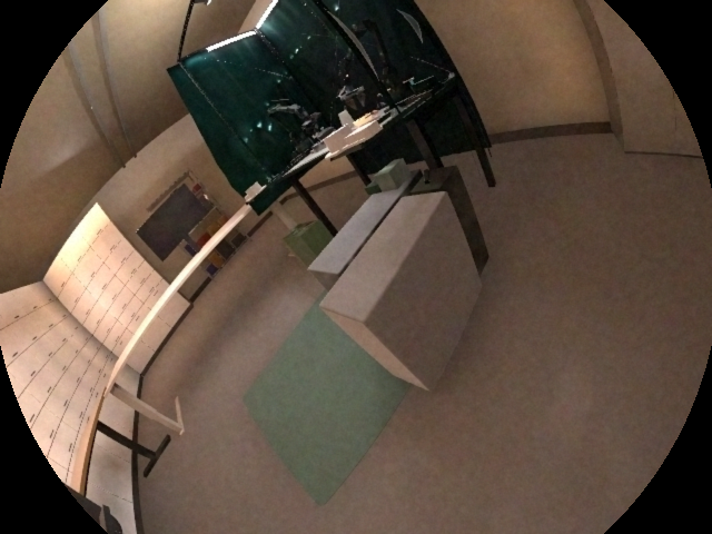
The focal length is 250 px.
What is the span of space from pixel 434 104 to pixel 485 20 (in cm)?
124.7

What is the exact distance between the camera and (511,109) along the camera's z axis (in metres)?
1.548

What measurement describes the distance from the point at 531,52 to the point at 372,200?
181.7 cm

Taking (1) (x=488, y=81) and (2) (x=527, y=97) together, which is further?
(1) (x=488, y=81)

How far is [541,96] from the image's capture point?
128.0 centimetres

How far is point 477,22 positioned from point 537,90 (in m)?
0.713

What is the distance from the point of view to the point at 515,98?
4.740 feet

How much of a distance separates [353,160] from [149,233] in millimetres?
1924

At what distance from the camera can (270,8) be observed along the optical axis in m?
1.103

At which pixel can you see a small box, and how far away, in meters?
(388, 175), 0.953 meters

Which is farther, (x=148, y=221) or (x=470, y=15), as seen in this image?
(x=148, y=221)

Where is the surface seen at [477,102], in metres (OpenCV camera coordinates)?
(1.069, -1.440, 1.694)

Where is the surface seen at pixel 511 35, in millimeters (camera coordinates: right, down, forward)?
(1160, -1733, 1031)

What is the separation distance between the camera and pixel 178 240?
183.0cm

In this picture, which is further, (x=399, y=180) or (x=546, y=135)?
(x=546, y=135)

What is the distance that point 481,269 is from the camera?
1065mm

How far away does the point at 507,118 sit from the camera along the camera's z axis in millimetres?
1632

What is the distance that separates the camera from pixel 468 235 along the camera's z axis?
0.953m
